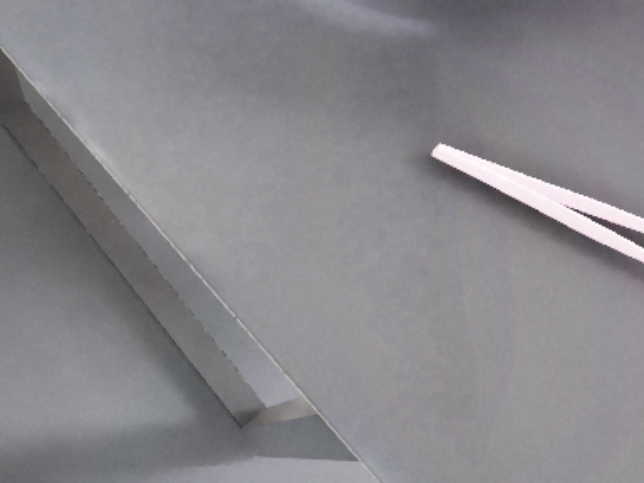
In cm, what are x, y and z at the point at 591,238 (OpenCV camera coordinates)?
(7.8, -0.1, 27.6)

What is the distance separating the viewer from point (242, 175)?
0.852 feet

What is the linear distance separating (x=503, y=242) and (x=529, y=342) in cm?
2.9

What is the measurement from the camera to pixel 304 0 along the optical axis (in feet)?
0.90

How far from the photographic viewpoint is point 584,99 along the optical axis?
0.28 metres

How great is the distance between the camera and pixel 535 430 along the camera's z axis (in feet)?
0.85

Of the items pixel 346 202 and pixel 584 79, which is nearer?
pixel 346 202

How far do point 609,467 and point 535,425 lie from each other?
24 millimetres

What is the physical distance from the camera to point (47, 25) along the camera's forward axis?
25.8 cm

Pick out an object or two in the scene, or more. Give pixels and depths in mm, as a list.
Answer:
- pink tweezers (515, 181): 269 mm

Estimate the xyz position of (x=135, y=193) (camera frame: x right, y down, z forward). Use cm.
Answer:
(-4.9, -1.3, 25.3)

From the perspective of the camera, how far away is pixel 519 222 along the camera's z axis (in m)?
0.27

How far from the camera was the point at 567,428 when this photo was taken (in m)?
0.26

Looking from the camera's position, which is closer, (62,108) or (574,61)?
(62,108)

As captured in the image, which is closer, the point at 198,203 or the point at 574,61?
the point at 198,203

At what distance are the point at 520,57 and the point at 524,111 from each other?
0.055ft

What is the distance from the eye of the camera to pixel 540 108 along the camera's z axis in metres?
0.28
